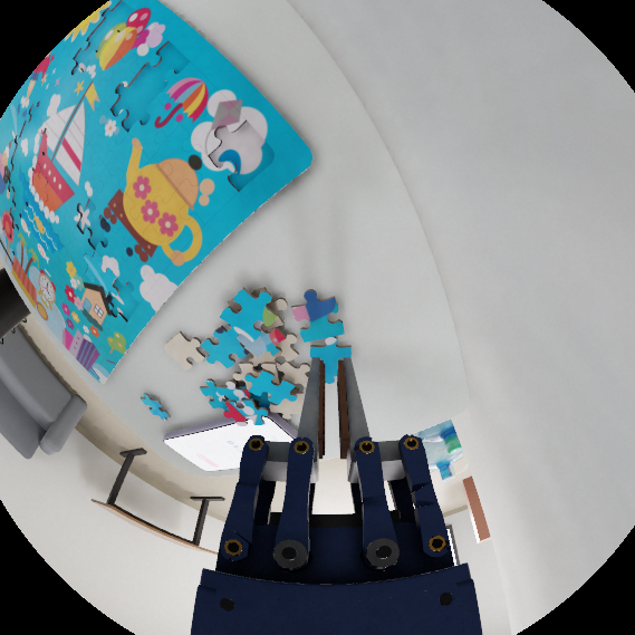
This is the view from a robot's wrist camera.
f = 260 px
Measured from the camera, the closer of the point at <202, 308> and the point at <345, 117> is the point at <345, 117>.
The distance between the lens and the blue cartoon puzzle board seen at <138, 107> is 0.090 m.
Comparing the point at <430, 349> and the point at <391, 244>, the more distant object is the point at <430, 349>.
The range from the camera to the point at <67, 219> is 0.120 m.
